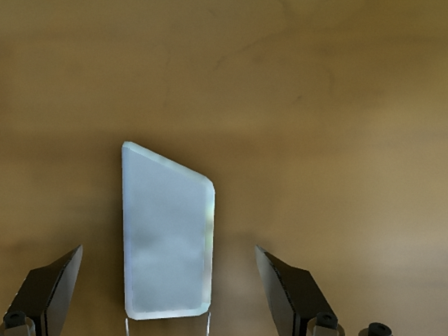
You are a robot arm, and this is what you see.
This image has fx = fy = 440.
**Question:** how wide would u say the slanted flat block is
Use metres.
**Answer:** ~0.041 m

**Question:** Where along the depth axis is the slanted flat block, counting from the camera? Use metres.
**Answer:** ~0.200 m

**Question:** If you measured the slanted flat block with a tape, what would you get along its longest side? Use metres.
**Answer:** ~0.070 m

